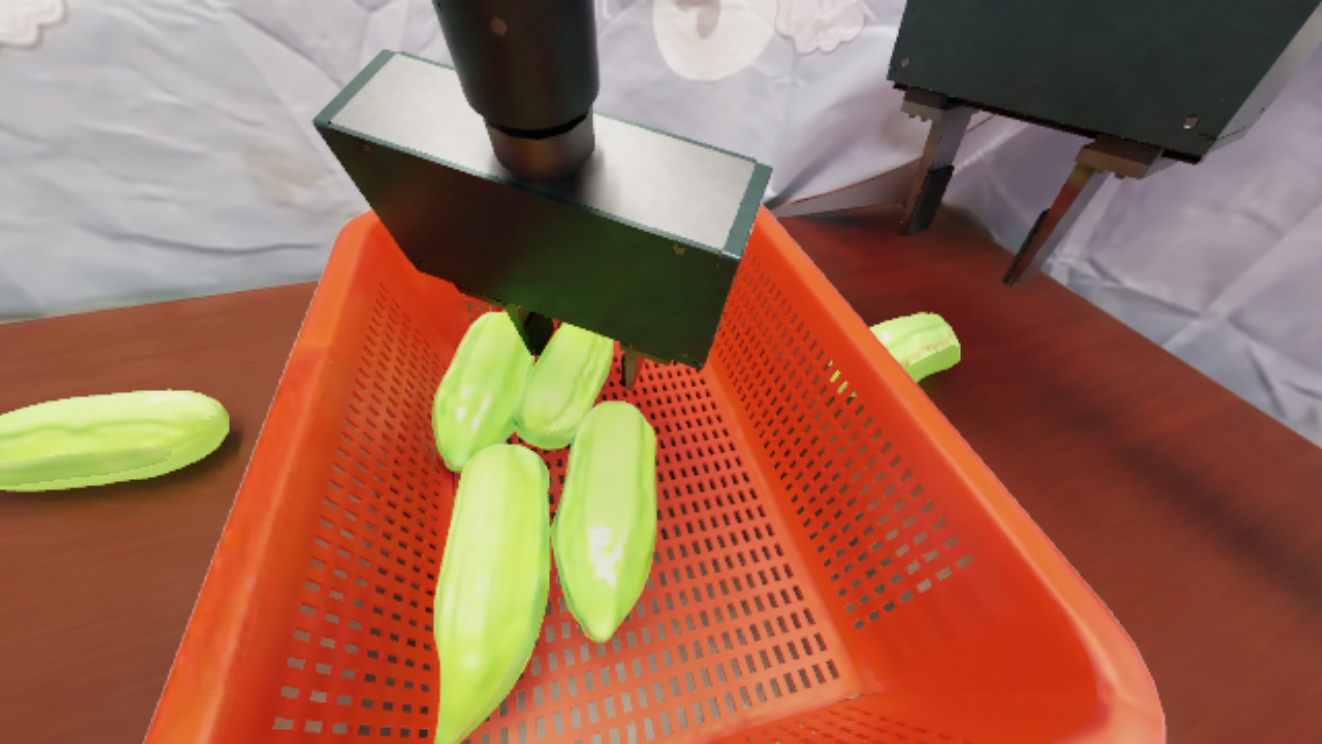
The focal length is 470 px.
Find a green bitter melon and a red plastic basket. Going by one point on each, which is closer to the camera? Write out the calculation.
Green bitter melon: pixel (602, 592), depth ≈ 19.9 cm
Red plastic basket: pixel (998, 683), depth ≈ 16.1 cm
Compare the depths: 16.1 < 19.9
Closer: red plastic basket
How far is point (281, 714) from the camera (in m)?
0.130
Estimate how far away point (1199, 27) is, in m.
0.171
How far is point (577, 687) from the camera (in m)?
0.208
